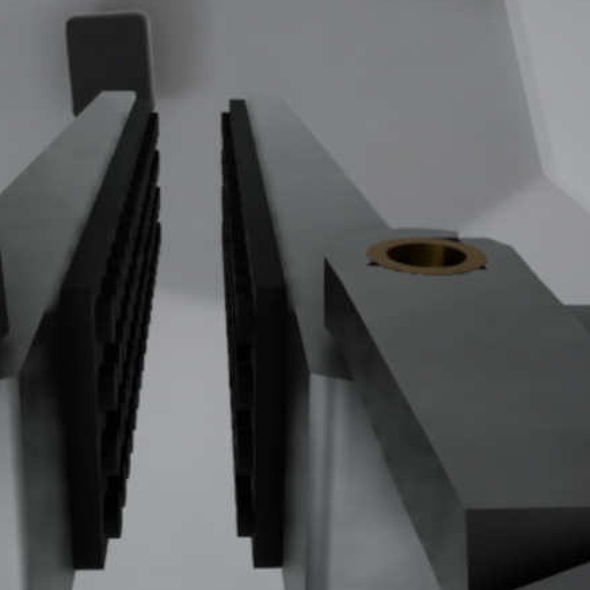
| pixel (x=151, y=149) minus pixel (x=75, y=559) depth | 4.4 centimetres |
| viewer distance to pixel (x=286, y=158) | 9.5 centimetres |
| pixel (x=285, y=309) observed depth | 6.4 centimetres |
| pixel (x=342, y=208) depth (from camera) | 7.9 centimetres |
